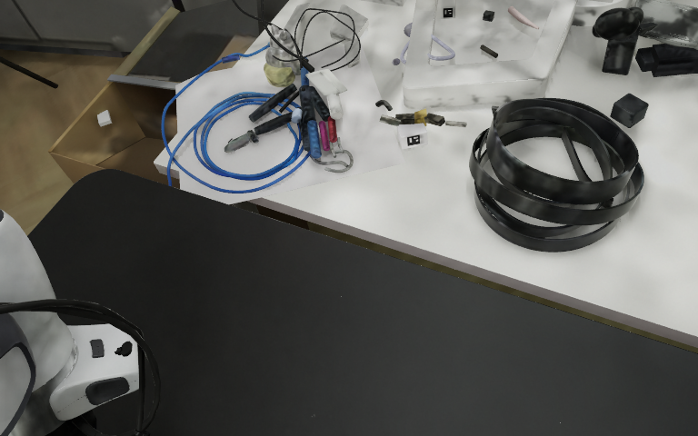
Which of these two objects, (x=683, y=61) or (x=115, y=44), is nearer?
(x=683, y=61)

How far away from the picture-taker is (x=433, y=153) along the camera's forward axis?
88.9 cm

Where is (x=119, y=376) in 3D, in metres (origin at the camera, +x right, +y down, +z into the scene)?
(-0.179, 0.123, 0.467)

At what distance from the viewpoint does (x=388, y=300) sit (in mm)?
725

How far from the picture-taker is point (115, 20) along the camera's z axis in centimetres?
209.2

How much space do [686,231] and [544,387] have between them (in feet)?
0.968

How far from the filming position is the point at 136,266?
2.650ft

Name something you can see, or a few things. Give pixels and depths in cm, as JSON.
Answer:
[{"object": "black coiled band", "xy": [527, 208], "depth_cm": 72.8}]

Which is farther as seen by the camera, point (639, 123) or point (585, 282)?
point (639, 123)

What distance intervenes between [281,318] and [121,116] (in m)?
0.980

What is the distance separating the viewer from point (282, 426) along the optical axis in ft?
2.135

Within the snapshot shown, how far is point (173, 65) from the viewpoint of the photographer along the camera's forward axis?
1423 mm

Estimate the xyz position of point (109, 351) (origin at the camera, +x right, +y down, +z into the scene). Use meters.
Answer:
(-0.193, 0.107, 0.484)

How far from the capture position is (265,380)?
685 mm

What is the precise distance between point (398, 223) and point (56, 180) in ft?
5.185

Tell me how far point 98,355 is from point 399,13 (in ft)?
2.787

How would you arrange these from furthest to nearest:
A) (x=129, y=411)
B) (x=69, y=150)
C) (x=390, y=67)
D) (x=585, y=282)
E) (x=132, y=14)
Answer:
(x=132, y=14), (x=69, y=150), (x=390, y=67), (x=585, y=282), (x=129, y=411)

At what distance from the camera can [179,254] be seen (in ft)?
2.657
